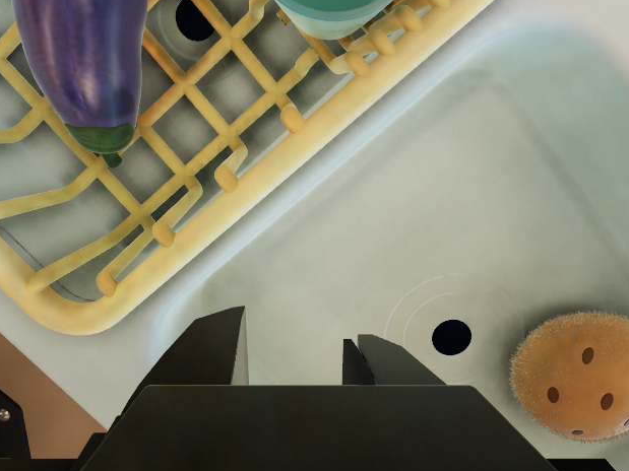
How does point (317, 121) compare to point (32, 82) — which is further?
point (32, 82)

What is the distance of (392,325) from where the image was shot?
0.659ft

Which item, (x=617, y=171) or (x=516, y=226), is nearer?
(x=617, y=171)

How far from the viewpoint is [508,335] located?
7.96 inches

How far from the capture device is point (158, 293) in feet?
0.437

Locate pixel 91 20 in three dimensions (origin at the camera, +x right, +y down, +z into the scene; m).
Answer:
(-0.065, -0.062, 0.121)

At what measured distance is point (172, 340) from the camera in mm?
157

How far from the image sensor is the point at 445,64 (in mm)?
117

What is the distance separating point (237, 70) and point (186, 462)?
0.164m

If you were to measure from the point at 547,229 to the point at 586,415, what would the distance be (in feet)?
0.243

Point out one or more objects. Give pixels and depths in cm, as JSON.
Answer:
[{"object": "orange-brown cookie", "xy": [558, 379], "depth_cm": 17.5}, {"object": "purple eggplant", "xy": [103, 104], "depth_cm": 13.4}]

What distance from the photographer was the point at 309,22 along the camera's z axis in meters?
0.102

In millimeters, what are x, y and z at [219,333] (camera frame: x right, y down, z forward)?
(-21, 21, 92)

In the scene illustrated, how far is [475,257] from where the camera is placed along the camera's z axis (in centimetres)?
19.1

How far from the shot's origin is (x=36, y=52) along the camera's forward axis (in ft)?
0.404

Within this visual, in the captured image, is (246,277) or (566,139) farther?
(246,277)

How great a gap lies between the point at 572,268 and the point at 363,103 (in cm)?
13.6

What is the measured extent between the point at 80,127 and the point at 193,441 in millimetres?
142
